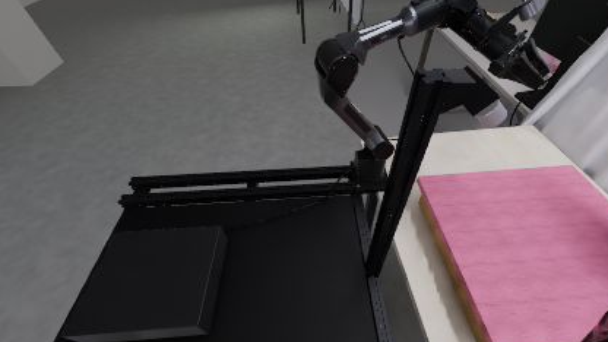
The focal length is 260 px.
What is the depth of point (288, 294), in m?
0.63
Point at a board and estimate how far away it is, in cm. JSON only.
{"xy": [491, 233], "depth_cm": 62.9}
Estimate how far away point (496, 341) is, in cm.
47.9
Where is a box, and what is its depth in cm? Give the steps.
Position in the image: (142, 288)
Opposite edges: (141, 231), (148, 338)
Size in the image = √((148 − 141)² + (338 − 231)²) = 107 px
True size ≈ 24.7 cm
Depth = focal length × true size / size in the image = 260 × 24.7 / 107 = 60.0 cm
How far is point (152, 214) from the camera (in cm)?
78.5
